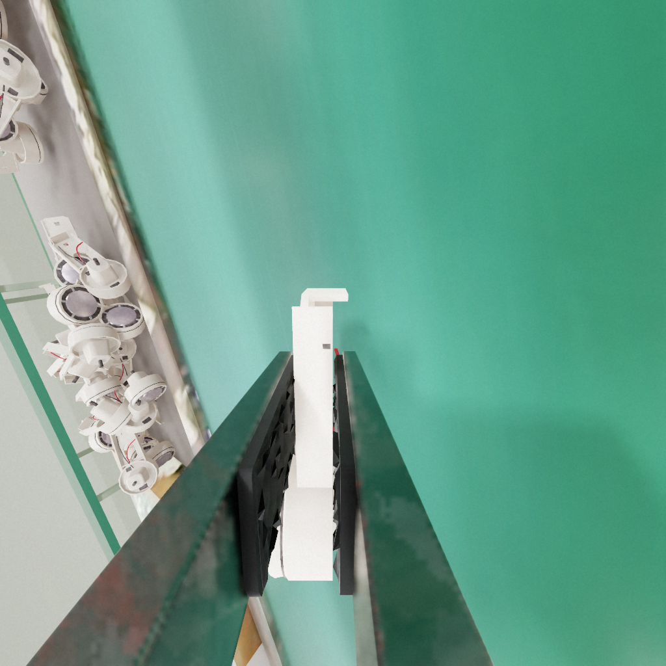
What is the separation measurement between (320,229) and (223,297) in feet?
0.385

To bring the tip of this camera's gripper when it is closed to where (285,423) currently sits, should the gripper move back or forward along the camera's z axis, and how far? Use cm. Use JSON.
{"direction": "back", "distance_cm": 2.7}

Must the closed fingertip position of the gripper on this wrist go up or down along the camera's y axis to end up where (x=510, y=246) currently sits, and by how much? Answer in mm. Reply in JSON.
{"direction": "up", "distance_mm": 50}

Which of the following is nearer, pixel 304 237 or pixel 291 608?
pixel 304 237

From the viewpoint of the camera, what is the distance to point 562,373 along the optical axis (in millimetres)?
111

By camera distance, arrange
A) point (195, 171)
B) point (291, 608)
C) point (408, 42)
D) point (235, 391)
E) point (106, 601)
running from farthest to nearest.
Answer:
point (291, 608) → point (235, 391) → point (195, 171) → point (408, 42) → point (106, 601)

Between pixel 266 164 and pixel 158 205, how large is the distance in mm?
144

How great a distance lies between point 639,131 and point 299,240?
139 millimetres

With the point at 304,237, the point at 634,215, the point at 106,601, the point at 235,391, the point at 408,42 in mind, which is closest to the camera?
the point at 106,601

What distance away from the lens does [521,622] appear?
0.158 metres

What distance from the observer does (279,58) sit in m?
0.141

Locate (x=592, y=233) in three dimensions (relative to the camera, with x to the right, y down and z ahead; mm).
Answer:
(86, -33, 94)

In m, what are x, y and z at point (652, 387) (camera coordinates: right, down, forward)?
(0.109, 0.019, 0.097)

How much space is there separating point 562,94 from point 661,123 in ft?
0.090

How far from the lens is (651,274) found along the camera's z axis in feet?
0.293

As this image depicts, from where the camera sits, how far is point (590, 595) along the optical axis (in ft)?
0.429

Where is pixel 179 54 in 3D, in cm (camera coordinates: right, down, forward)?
(-9.7, -17.7, 18.1)

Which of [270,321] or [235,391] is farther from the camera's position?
[235,391]

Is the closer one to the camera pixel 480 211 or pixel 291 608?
pixel 480 211

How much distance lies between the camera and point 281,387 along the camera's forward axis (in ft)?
0.206

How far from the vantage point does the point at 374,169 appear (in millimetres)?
130

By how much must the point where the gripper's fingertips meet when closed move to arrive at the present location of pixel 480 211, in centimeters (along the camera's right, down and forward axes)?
(6.2, -6.5, 2.1)

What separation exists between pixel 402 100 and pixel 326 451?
13.6 cm

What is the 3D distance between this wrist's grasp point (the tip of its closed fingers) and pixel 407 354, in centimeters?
7.4

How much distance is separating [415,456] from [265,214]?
174mm

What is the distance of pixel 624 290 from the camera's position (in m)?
0.094

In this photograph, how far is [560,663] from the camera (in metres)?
0.151
